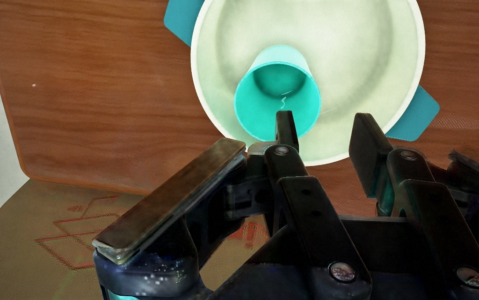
the spot at pixel (262, 228) relative offset (hand frame): left 0.022 m / down 0.157 m / forward 0.110 m
the spot at pixel (137, 66) range from camera: 0.271 m
jaw tip to the spot at pixel (99, 127) distance: 0.205 m
